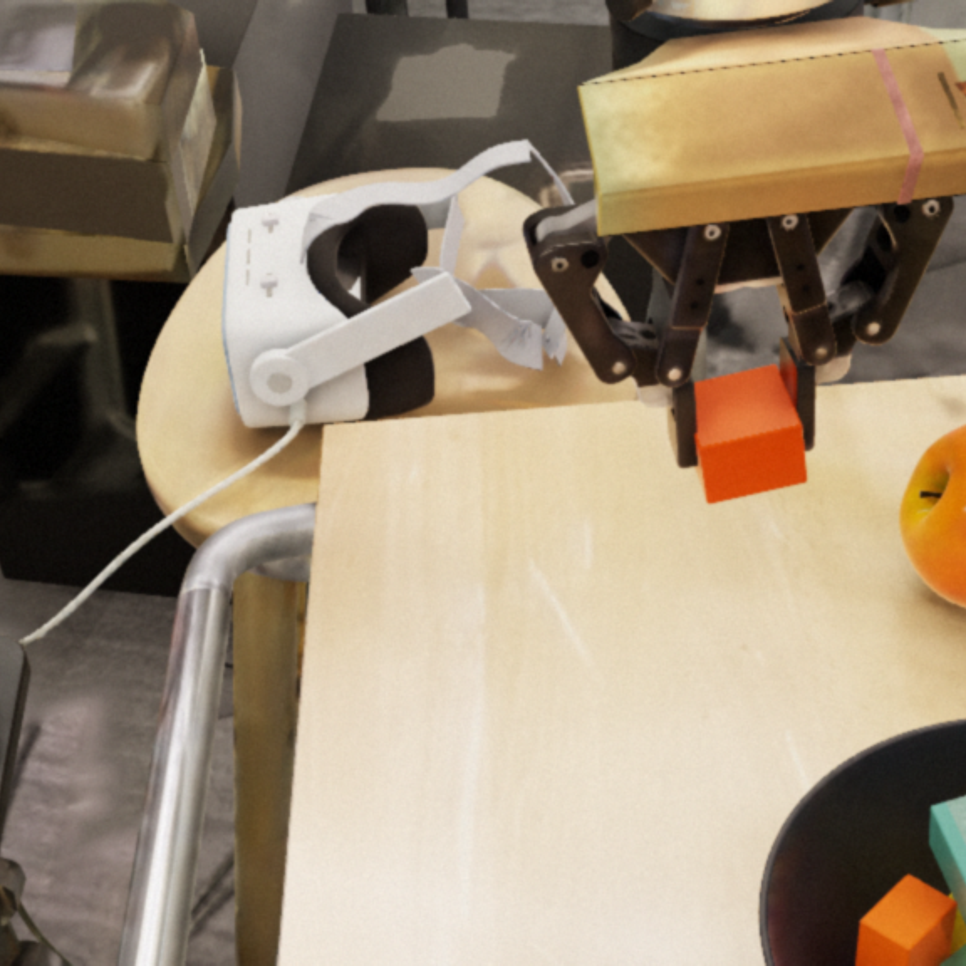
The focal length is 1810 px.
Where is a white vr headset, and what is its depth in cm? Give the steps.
Pixel: (302, 312)
Edge pixels: (374, 182), (428, 403)
Span in pixels = √((428 - 374)² + (403 - 182)²) = 228 px
Physical span ≈ 13.1 cm
Distance = focal length · physical span / span in pixels = 1810 · 13.1 / 228 = 104.0 cm
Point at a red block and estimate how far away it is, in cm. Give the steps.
Pixel: (743, 430)
Edge pixels: (731, 374), (758, 492)
Span in pixels = √((758 - 731)² + (492 - 374)²) = 121 px
Physical span ≈ 4.4 cm
Distance = focal length · physical span / span in pixels = 1810 · 4.4 / 121 = 65.8 cm
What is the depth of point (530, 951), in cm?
61.5
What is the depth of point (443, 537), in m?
0.794
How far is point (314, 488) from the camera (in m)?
1.004
